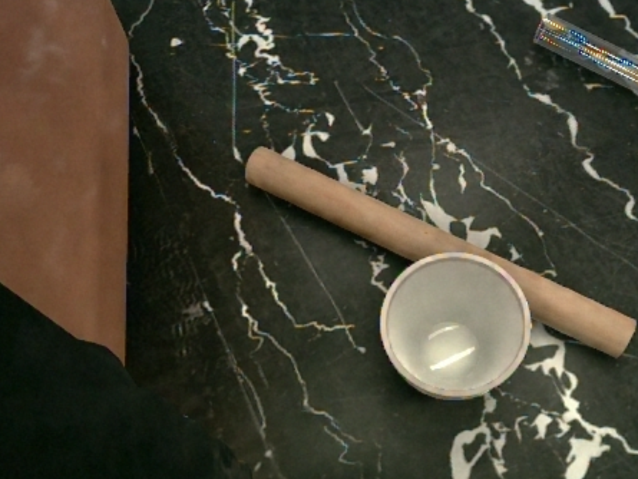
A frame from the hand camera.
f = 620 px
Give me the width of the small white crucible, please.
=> 4.5 cm
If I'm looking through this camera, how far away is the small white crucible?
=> 22.2 cm
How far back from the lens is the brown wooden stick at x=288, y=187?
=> 22.7 cm
